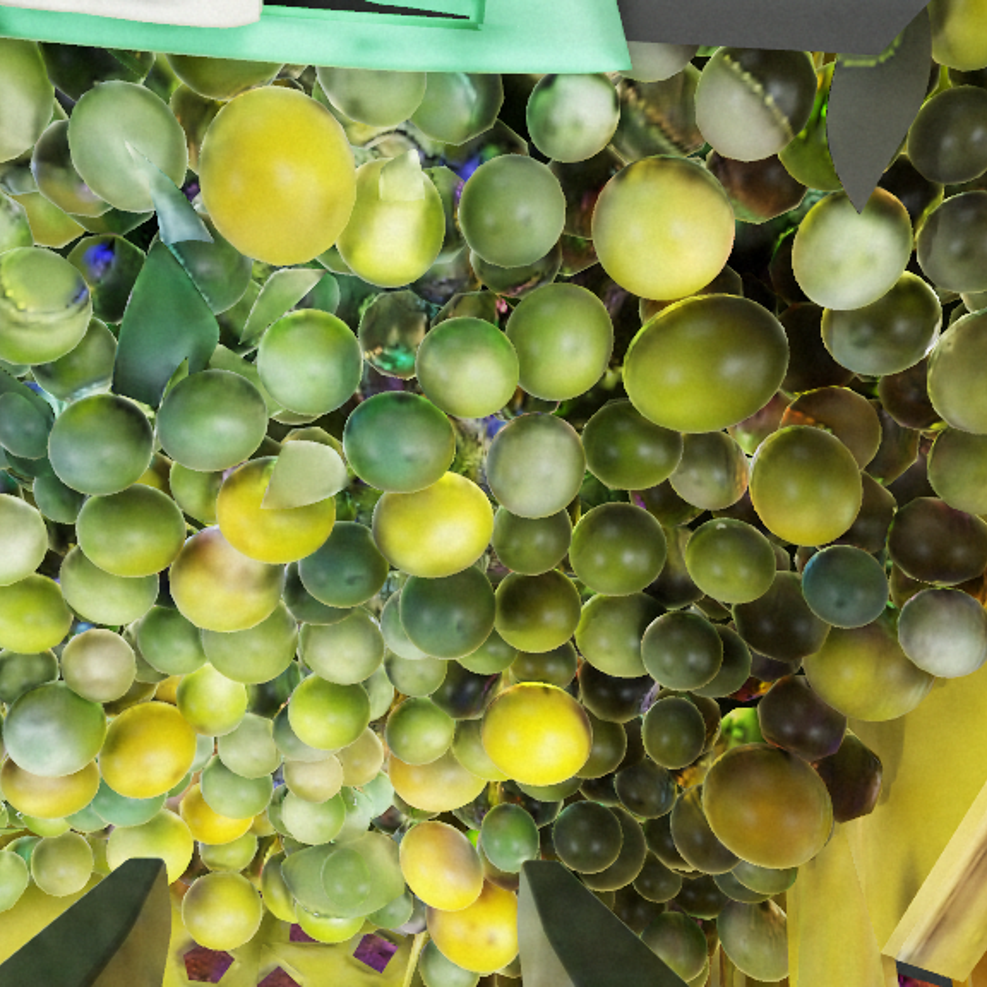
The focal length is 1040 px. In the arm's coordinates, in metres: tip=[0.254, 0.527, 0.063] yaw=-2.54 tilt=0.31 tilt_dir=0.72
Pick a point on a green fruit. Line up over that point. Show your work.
Green fruit: pixel (206, 422)
Where the gripper would land: (514, 491)
Error right in the picture ≈ -0.053 m
Error up in the picture ≈ 0.017 m
Picture right, in the arm's axes = (cos(yaw), sin(yaw)) = (cos(-2.54), sin(-2.54)) = (-0.824, -0.566)
Picture up, in the arm's axes = (-sin(yaw), cos(yaw)) = (0.566, -0.824)
Move = error right * picture right + error up * picture up = -0.053 * (-0.824, -0.566) + 0.017 * (0.566, -0.824) = (0.053, 0.016) m
New position = tip + move = (0.254, 0.527) + (0.053, 0.016) = (0.307, 0.543) m
Length of the move = sqrt(0.053^2 + 0.016^2) = 0.055 m
Already lined up (within 0.02 m)? 0.055 >= 0.02, so no
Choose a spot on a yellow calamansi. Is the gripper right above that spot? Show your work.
Yellow calamansi: pixel (131, 753)
Where the gripper would land: (514, 491)
Error right in the picture ≈ -0.091 m
Error up in the picture ≈ -0.085 m
Picture right, in the arm's axes = (cos(yaw), sin(yaw)) = (cos(-2.54), sin(-2.54)) = (-0.824, -0.566)
Picture up, in the arm's axes = (-sin(yaw), cos(yaw)) = (0.566, -0.824)
Move = error right * picture right + error up * picture up = -0.091 * (-0.824, -0.566) + (-0.085) * (0.566, -0.824) = (0.027, 0.122) m
New position = tip + move = (0.254, 0.527) + (0.027, 0.122) = (0.281, 0.649) m
Length of the move = sqrt(0.027^2 + 0.122^2) = 0.125 m
Lined up (within 0.02 m)? 0.125 >= 0.02, so no
